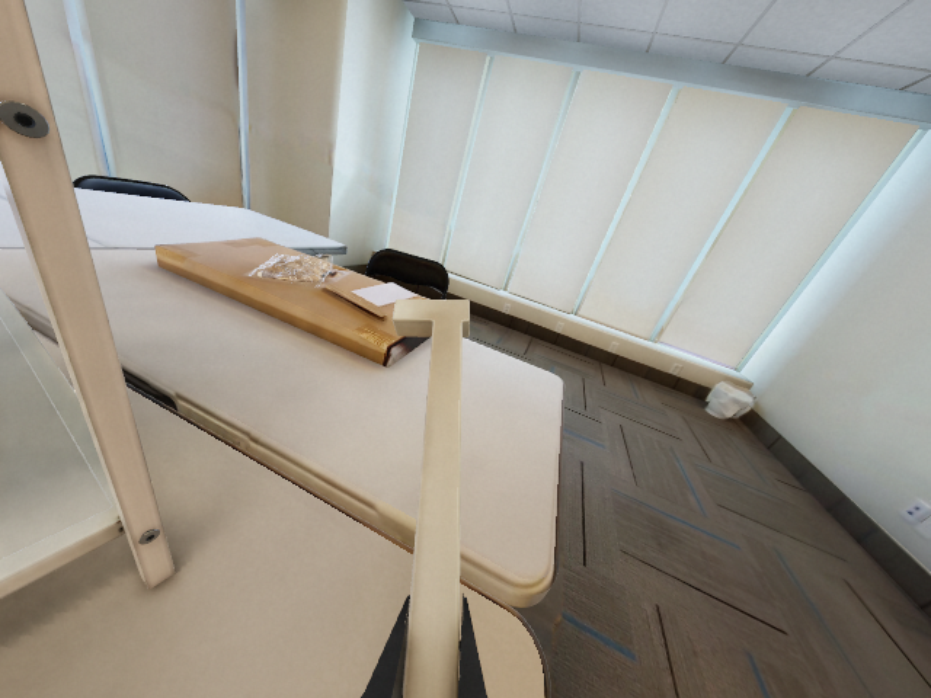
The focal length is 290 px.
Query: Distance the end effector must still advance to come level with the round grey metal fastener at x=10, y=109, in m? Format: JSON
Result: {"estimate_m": 0.046}
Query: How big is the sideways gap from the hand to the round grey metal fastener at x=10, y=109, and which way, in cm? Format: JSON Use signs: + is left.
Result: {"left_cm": 15.5}
